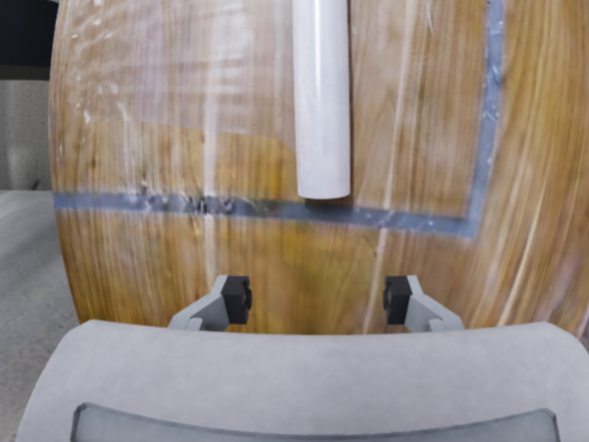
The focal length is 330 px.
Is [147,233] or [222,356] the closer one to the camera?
[222,356]

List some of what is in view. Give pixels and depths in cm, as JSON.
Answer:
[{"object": "plastic film", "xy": [156, 34], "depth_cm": 26.9}]

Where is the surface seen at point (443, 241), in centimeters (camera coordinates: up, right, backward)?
(-1.9, 14.9, -30.3)

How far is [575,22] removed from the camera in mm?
214

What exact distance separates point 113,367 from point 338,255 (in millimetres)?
252

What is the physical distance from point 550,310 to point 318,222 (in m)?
0.322

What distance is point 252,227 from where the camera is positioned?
318 mm

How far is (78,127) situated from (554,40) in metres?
0.520

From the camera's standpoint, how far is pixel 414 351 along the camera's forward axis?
91 millimetres

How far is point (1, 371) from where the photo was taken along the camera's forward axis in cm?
30.1

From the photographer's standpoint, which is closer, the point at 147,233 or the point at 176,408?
the point at 176,408

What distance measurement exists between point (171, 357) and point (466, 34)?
13.06 inches

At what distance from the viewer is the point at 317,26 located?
21.9 cm

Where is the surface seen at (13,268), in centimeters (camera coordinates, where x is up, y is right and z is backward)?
(-9.5, -68.2, -57.8)

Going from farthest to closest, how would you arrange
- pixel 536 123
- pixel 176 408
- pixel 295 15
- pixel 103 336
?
pixel 536 123 → pixel 295 15 → pixel 103 336 → pixel 176 408

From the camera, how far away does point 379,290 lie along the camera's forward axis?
1.067 feet

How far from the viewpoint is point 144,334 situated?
0.340 feet

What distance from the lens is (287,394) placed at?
8.1 cm
